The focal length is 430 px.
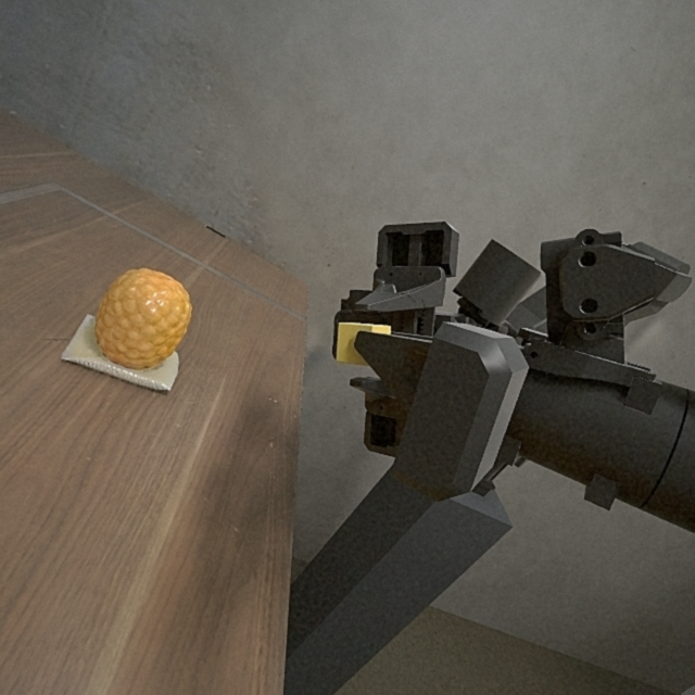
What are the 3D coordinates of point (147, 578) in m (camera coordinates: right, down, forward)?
(-0.139, 0.160, 0.297)

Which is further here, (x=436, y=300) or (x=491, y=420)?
(x=436, y=300)

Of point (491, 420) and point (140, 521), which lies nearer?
point (491, 420)

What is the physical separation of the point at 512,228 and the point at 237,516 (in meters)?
0.92

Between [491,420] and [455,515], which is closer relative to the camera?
[491,420]

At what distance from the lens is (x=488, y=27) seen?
0.84m

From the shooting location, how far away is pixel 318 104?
34.76 inches

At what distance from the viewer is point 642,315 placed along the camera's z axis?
1.770ft

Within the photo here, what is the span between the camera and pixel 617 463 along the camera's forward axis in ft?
0.57

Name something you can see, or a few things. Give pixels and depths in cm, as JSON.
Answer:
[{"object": "bumpy orange ball", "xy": [126, 320], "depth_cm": 40.3}]

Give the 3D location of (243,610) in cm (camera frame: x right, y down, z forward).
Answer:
(-7.7, 19.5, 31.6)

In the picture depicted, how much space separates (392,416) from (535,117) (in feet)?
2.89

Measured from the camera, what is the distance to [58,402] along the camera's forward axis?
1.223 ft

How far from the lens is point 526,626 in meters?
1.73

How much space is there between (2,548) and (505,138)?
1048 millimetres

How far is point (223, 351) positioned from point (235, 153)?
535 millimetres

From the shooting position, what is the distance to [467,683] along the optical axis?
1.45m

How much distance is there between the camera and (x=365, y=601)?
2.313ft
